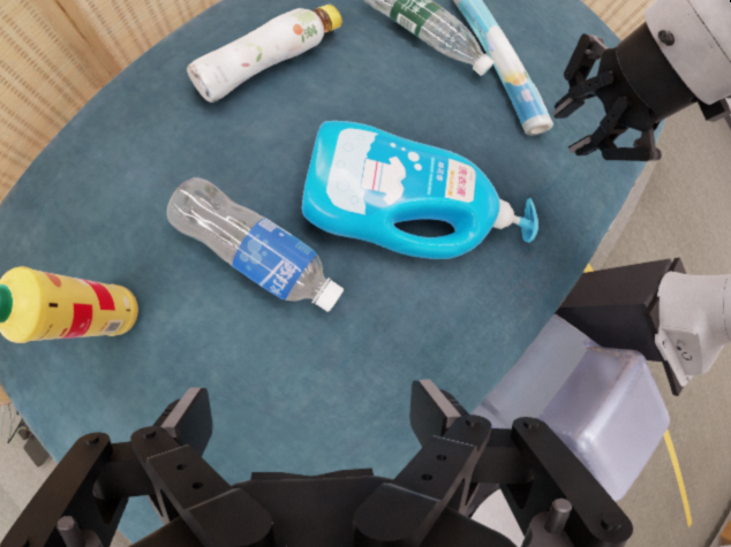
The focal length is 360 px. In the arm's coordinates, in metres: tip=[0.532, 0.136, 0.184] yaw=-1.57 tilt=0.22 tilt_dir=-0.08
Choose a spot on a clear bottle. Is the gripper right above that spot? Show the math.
Clear bottle: at (198, 219)
Spot straight below the gripper: (305, 350)
Error right in the image ≈ -0.107 m
Error up in the image ≈ 0.143 m
Image right, in the arm's axes = (cos(yaw), sin(yaw)) = (cos(-1.57), sin(-1.57)) = (0.001, -1.000)
Image up, in the arm's axes = (-sin(yaw), cos(yaw)) = (1.000, 0.001)
Move = error right × image right + error up × image up = -0.107 × (0.001, -1.000) + 0.143 × (1.000, 0.001) = (0.143, 0.107) m
New position = tip + move = (0.532, 0.136) + (0.143, 0.107) = (0.675, 0.243) m
Length of the move = √(0.143² + 0.107²) = 0.179 m
Lined up (within 0.02 m)? 0.179 ≥ 0.02, so no
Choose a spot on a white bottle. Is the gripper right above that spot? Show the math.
White bottle: at (255, 51)
Spot straight below the gripper: (305, 350)
Error right in the image ≈ -0.053 m
Error up in the image ≈ 0.373 m
Image right, in the arm's axes = (cos(yaw), sin(yaw)) = (cos(-1.57), sin(-1.57)) = (0.001, -1.000)
Image up, in the arm's axes = (-sin(yaw), cos(yaw)) = (1.000, 0.001)
Move = error right × image right + error up × image up = -0.053 × (0.001, -1.000) + 0.373 × (1.000, 0.001) = (0.373, 0.053) m
New position = tip + move = (0.532, 0.136) + (0.373, 0.053) = (0.905, 0.189) m
Length of the move = √(0.373² + 0.053²) = 0.377 m
Lined up (within 0.02 m)? 0.377 ≥ 0.02, so no
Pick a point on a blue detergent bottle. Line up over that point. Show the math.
Blue detergent bottle: at (409, 175)
Spot straight below the gripper: (305, 350)
Error right in the image ≈ 0.116 m
Error up in the image ≈ 0.185 m
Image right, in the arm's axes = (cos(yaw), sin(yaw)) = (cos(-1.57), sin(-1.57)) = (0.001, -1.000)
Image up, in the arm's axes = (-sin(yaw), cos(yaw)) = (1.000, 0.001)
Move = error right × image right + error up × image up = 0.116 × (0.001, -1.000) + 0.185 × (1.000, 0.001) = (0.185, -0.116) m
New position = tip + move = (0.532, 0.136) + (0.185, -0.116) = (0.717, 0.020) m
Length of the move = √(0.185² + (-0.116)²) = 0.218 m
Already lined up (within 0.02 m)? 0.218 ≥ 0.02, so no
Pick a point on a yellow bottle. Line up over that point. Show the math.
Yellow bottle: at (73, 299)
Spot straight below the gripper: (305, 350)
Error right in the image ≈ -0.204 m
Error up in the image ≈ 0.060 m
Image right, in the arm's axes = (cos(yaw), sin(yaw)) = (cos(-1.57), sin(-1.57)) = (0.001, -1.000)
Image up, in the arm's axes = (-sin(yaw), cos(yaw)) = (1.000, 0.001)
Move = error right × image right + error up × image up = -0.204 × (0.001, -1.000) + 0.060 × (1.000, 0.001) = (0.060, 0.204) m
New position = tip + move = (0.532, 0.136) + (0.060, 0.204) = (0.592, 0.340) m
Length of the move = √(0.060² + 0.204²) = 0.213 m
Already lined up (within 0.02 m)? 0.213 ≥ 0.02, so no
